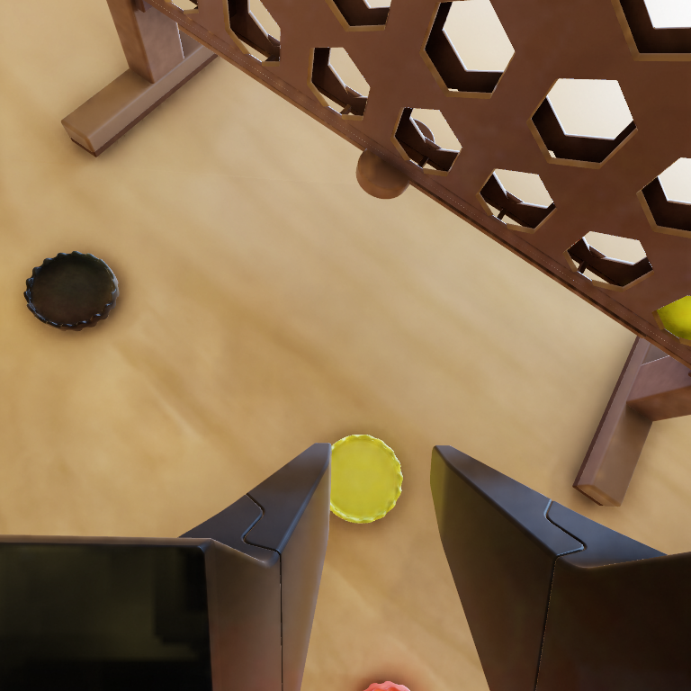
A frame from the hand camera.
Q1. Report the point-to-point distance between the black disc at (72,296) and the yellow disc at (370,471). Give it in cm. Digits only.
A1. 13.4

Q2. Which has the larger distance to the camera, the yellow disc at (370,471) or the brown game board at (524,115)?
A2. yellow disc

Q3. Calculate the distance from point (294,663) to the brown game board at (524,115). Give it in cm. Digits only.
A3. 13.3

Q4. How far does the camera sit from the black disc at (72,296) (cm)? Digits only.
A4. 17.1

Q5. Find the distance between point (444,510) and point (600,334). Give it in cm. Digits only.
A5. 16.0

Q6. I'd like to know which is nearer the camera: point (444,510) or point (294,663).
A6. point (294,663)

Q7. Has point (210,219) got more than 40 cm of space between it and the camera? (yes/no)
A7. no

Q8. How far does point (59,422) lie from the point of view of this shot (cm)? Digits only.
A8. 16.1

